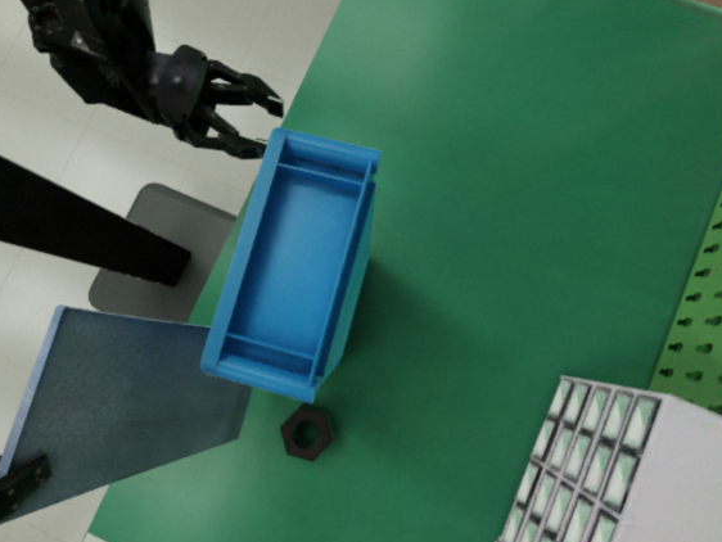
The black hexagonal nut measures 10.4 centimetres across.
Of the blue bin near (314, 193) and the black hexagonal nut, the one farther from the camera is the black hexagonal nut.
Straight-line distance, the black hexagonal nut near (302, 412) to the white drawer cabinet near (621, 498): 46.6 centimetres.
